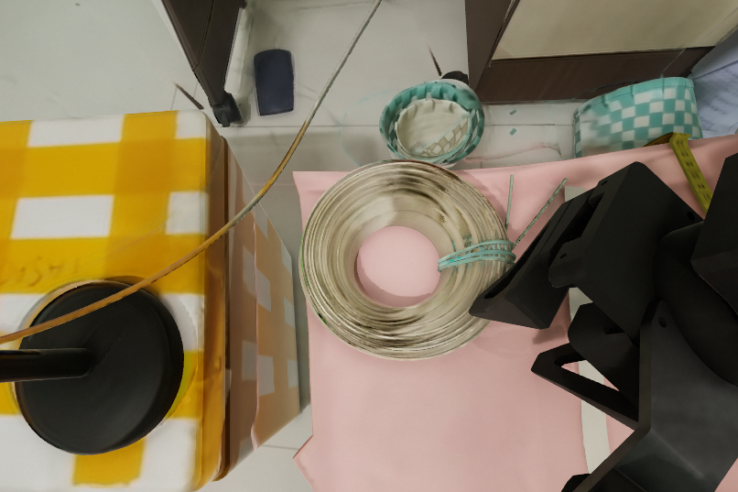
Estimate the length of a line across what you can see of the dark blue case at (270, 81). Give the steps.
True size: about 8.3 cm
Edge pixels: (255, 83), (293, 79)
Size in pixels = sqrt((293 - 255)^2 + (83 - 79)^2) = 38 px
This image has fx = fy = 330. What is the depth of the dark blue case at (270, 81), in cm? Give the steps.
Depth = focal length * true size / size in pixels = 330 * 8.3 / 38 = 72.1 cm
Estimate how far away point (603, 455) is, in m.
0.222
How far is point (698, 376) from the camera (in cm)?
10.3
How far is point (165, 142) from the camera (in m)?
0.268
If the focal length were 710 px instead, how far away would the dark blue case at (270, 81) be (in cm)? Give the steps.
Depth = focal length * true size / size in pixels = 710 * 8.3 / 38 = 155.1 cm
